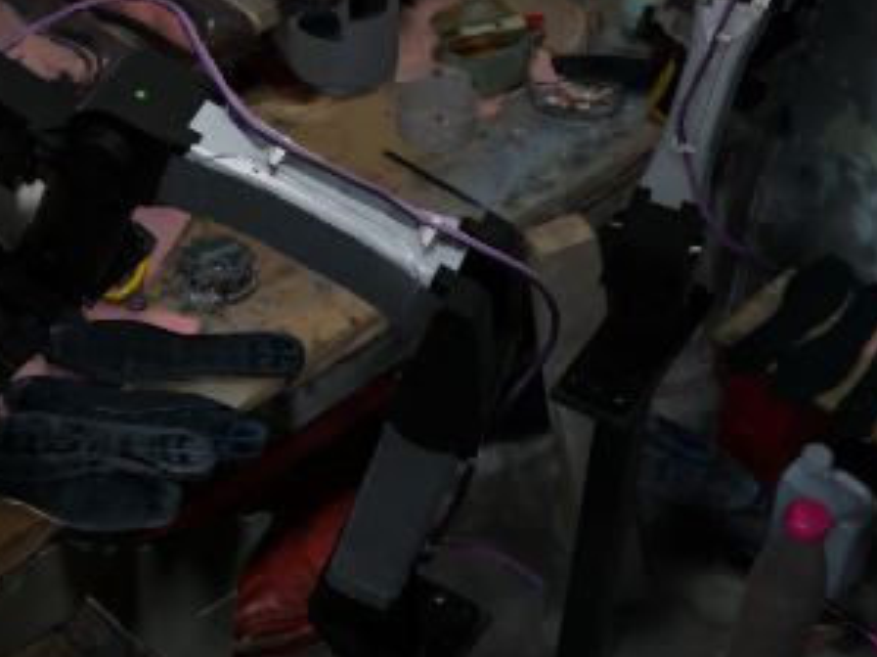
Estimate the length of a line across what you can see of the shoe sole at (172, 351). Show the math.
Physical span ≈ 24.3 cm
Edges: (43, 351), (305, 351)
Span in the image = 305 − 43 = 262 px
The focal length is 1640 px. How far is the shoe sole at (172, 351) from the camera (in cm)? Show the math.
Depth = focal length × physical span ÷ span in the image = 1640 × 24.3 ÷ 262 = 152.1 cm
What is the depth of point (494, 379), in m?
1.012
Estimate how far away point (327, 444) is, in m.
2.201
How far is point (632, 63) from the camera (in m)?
1.905
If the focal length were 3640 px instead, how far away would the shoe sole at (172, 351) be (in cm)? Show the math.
Depth = focal length × physical span ÷ span in the image = 3640 × 24.3 ÷ 262 = 337.6 cm
